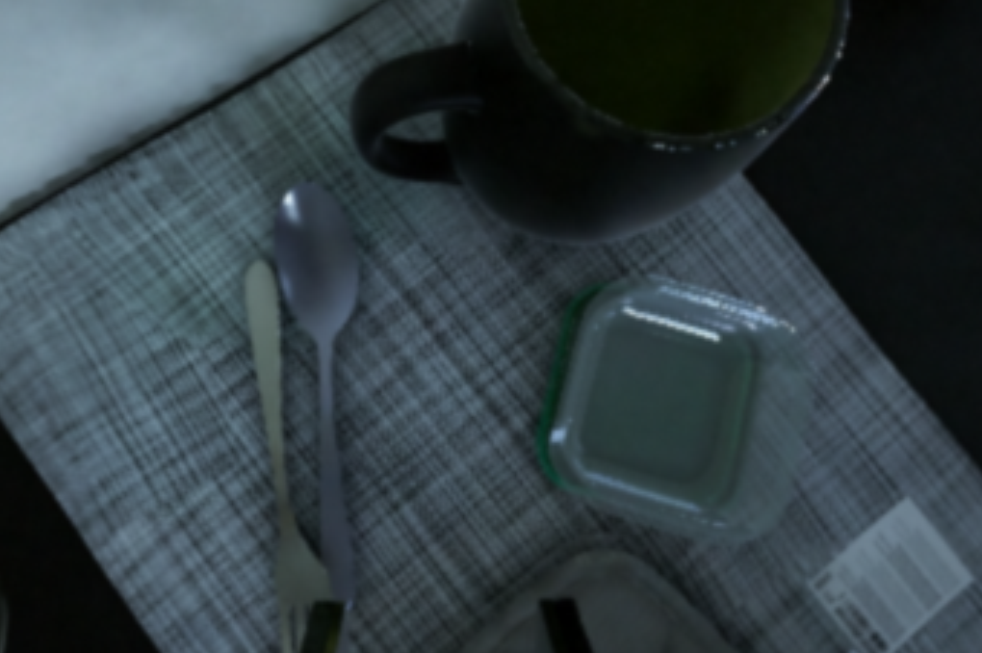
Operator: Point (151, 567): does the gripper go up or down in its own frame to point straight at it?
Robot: Down
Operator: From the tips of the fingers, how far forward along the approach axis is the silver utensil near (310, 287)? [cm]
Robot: 12.7 cm
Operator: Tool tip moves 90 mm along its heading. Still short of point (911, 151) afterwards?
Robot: Yes
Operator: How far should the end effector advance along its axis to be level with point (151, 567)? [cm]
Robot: 8.7 cm
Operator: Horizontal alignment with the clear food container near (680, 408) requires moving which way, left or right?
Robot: Right
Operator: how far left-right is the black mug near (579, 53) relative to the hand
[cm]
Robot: Right 6.2 cm
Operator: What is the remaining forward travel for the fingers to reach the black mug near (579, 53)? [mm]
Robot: 151 mm
